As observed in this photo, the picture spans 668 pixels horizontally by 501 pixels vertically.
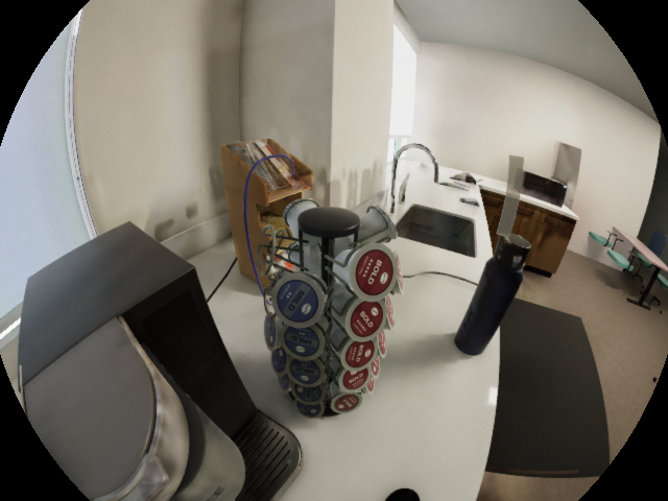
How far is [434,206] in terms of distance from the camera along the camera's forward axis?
138.5 centimetres

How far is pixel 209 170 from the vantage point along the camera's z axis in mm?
786

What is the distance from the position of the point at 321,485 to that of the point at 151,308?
1.153 ft

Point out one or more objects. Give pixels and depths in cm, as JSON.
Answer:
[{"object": "dark blue water bottle", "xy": [495, 290], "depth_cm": 38.4}, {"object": "coffee pod carousel", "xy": [339, 225], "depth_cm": 22.6}]

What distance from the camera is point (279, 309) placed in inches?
8.27

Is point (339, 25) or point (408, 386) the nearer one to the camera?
point (408, 386)

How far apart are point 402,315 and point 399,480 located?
0.401 metres

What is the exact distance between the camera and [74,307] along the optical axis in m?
0.116

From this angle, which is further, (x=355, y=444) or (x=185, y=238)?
(x=185, y=238)

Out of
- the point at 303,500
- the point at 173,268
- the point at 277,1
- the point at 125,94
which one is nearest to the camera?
the point at 173,268

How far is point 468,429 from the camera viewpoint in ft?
1.014

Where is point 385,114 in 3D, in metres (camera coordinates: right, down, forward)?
(0.249, -0.656, 1.016)

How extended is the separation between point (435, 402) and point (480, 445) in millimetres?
132

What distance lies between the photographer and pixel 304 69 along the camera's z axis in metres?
0.610

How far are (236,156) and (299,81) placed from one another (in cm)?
35.9

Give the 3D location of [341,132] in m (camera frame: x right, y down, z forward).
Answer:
(0.026, -0.388, 0.723)

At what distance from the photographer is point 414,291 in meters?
0.674

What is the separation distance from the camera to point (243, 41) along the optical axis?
64.3cm
